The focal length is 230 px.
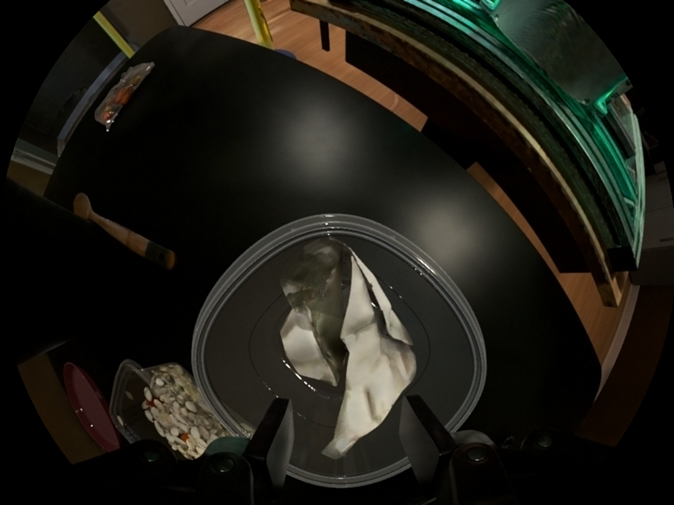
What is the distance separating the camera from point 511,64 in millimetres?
120

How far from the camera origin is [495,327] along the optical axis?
0.192 metres

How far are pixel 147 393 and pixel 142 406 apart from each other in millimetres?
35

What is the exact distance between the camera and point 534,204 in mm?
209

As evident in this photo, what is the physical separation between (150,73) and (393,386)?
57.0 cm

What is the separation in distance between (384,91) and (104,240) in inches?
48.22

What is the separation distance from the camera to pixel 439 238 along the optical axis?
201mm

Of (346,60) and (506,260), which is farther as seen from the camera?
(346,60)

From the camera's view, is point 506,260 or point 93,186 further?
point 93,186

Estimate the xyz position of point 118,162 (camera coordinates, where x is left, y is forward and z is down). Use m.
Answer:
(0.322, 0.219, -0.132)

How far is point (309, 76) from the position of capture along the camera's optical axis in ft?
0.715

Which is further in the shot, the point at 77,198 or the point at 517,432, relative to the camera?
the point at 77,198

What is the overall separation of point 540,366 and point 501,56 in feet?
1.123

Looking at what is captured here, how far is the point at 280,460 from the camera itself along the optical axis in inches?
1.91

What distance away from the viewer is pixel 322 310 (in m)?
0.171

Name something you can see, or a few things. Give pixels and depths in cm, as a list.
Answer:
- crumpled tissue (314,284): 15.8 cm
- wooden spoon (166,260): 19.8 cm

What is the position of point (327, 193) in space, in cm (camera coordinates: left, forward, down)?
(0.9, 20.6, -5.3)

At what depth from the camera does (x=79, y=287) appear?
152 millimetres
